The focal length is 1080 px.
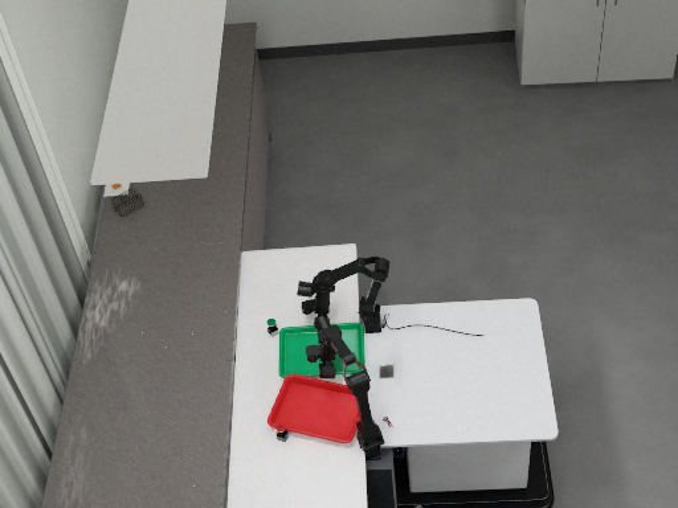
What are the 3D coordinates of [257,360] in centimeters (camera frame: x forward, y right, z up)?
(435.6, -32.9, -43.1)

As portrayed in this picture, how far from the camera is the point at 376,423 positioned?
4118 millimetres

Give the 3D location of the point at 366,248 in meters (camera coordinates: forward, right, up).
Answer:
(5.745, 0.145, 0.032)

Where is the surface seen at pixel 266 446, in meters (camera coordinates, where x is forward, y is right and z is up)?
(4.076, -0.273, -0.728)

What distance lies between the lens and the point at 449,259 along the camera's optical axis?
5639mm

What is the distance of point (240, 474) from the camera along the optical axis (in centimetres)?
400.3

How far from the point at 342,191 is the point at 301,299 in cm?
160.6

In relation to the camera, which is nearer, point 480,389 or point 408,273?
point 480,389

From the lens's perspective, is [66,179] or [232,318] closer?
[232,318]

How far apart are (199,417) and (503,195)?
252.5 cm

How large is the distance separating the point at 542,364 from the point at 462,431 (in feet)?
1.463

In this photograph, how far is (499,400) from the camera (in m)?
4.145

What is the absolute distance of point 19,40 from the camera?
4299 millimetres

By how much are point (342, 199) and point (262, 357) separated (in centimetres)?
183.2

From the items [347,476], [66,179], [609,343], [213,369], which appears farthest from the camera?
[609,343]

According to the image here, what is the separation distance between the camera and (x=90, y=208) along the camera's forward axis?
5.161 metres

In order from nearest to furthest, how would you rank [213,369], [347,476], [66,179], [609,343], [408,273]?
[347,476] → [213,369] → [66,179] → [609,343] → [408,273]

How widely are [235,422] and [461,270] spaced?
1.847 metres

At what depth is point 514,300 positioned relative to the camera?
4.470 m

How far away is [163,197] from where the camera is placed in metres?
4.912

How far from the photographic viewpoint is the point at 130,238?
15.589 feet

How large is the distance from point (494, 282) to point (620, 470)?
120.7 cm

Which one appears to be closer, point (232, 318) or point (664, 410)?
point (232, 318)
